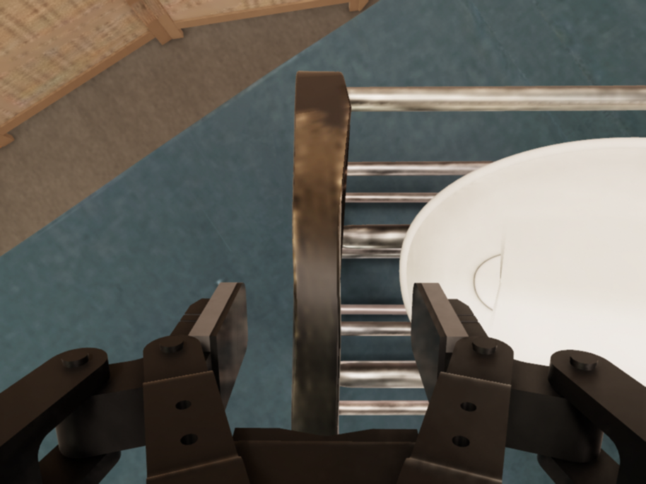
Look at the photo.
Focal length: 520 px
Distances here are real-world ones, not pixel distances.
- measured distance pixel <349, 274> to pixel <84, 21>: 89.2 centimetres
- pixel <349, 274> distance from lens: 55.7 centimetres
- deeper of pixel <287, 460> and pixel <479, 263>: Pixel <479, 263>
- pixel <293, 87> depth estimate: 56.4 centimetres
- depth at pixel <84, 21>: 108.4 centimetres
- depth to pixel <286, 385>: 55.5 centimetres
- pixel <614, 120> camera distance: 55.7 centimetres
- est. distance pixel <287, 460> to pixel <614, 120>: 59.4 centimetres
